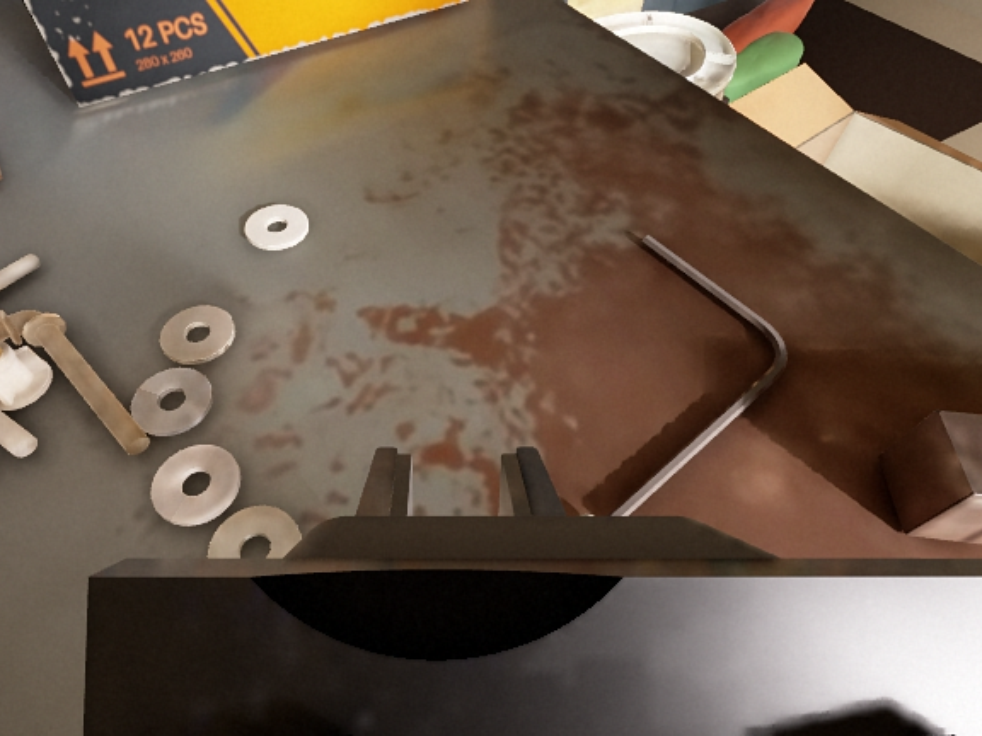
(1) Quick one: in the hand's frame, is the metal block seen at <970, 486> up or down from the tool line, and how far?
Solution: Down 2.4 cm.
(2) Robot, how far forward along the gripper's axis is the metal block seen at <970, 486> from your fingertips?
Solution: 3.9 cm.
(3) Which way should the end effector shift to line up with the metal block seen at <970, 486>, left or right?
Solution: Right.
